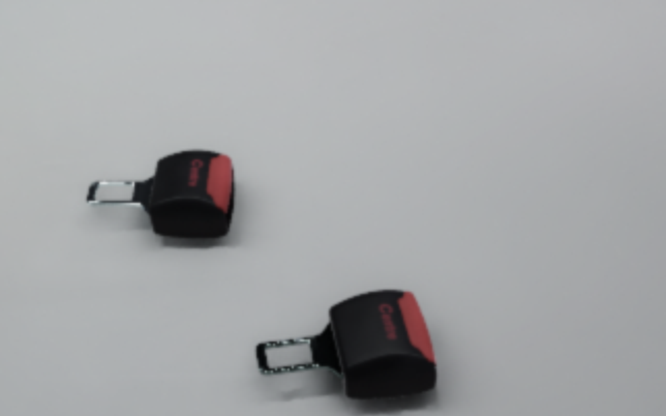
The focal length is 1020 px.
* **pixel (216, 79) camera distance (cm):** 70.4
* **straight-line distance pixel (557, 15) to pixel (106, 11) (cm):** 33.0
* **pixel (375, 385) camera depth (cm):** 50.9
* **far object pixel (106, 11) vs pixel (427, 400):** pixel (106, 11)
